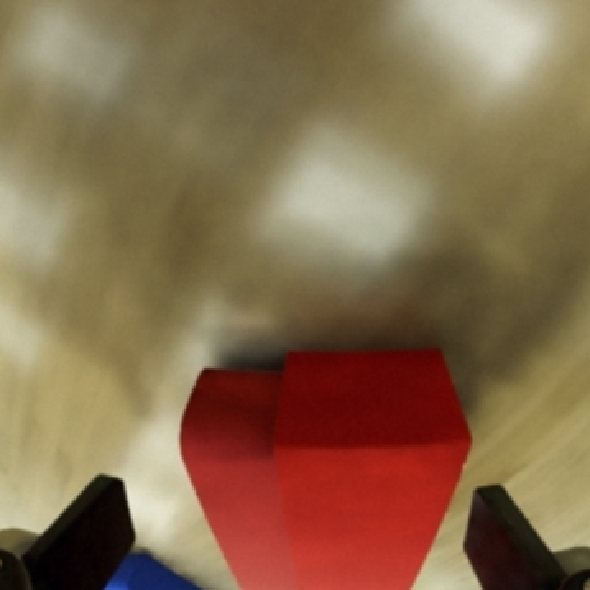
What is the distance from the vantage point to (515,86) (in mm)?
66

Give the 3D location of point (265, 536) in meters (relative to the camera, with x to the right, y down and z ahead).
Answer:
(-0.009, 0.065, 0.097)

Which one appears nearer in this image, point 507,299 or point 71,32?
point 71,32

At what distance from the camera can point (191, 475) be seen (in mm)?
85

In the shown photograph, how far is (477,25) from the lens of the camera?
0.061m

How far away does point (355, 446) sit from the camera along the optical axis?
0.242 ft

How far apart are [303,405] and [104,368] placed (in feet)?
0.211

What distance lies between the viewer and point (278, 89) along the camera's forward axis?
0.072m

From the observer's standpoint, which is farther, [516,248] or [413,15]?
[516,248]

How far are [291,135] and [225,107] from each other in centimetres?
1.4

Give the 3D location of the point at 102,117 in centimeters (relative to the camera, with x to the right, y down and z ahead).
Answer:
(-4.3, -3.6, 7.7)

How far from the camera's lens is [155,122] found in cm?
7.7

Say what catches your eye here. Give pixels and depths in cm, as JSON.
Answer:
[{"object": "red block", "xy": [375, 488], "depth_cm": 8.0}]

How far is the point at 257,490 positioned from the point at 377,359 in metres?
0.041

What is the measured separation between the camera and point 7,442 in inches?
5.85

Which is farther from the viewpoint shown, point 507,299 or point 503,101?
point 507,299

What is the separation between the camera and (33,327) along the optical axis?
4.31 inches

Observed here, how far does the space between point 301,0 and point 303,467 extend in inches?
3.53
